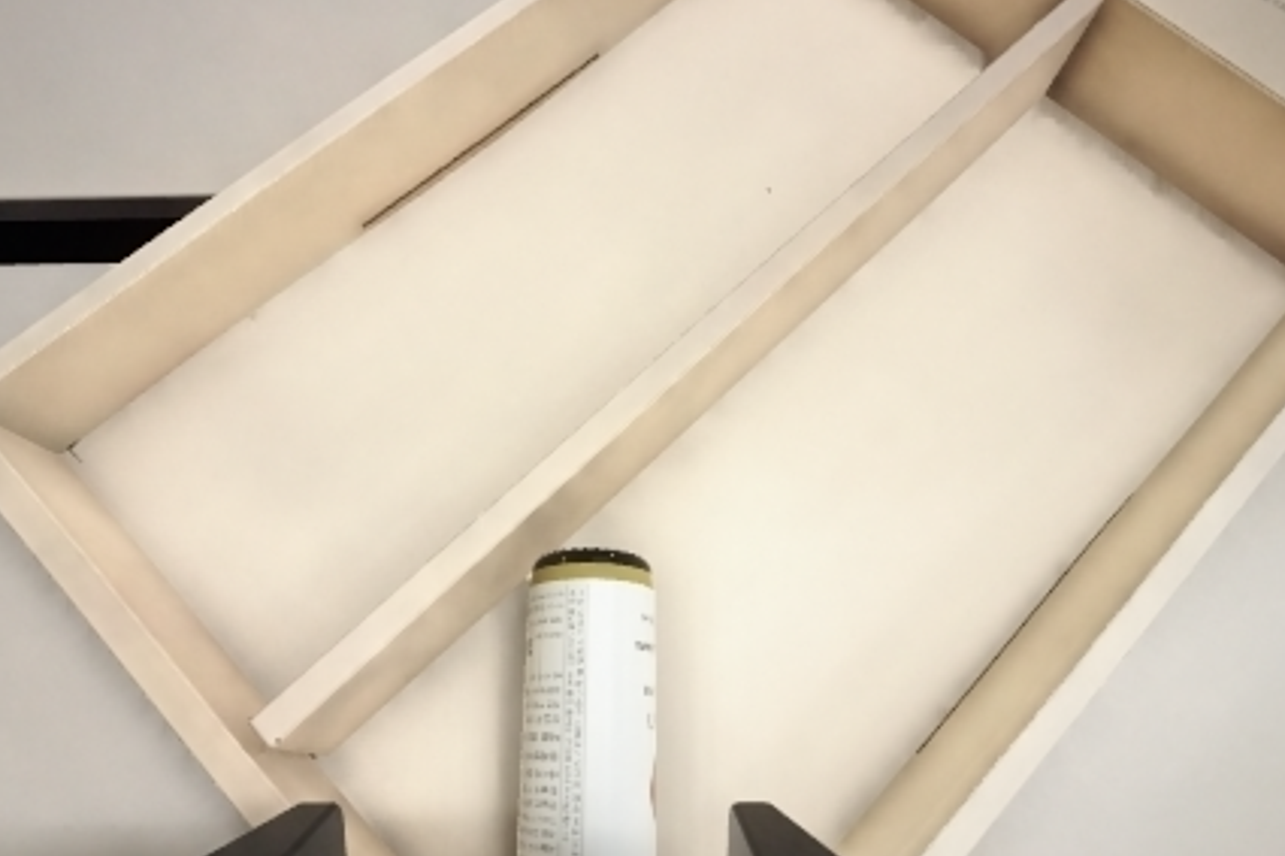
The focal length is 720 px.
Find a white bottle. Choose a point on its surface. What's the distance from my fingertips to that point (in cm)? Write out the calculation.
Where the fingertips would meet: pixel (537, 848), depth ≈ 7.6 cm
White bottle: pixel (575, 815), depth ≈ 11.5 cm
Ahead = object depth − fingertip depth = 11.5 − 7.6 = 3.9 cm
Right of the fingertips ≈ 0.3 cm
Down from the fingertips ≈ 1.2 cm
Total distance = √(ahead² + right² + down²) = √(3.9² + 0.3² + 1.2²) = 4.1 cm
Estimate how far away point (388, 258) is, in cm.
17.1
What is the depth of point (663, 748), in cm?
14.2
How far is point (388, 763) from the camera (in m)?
0.14
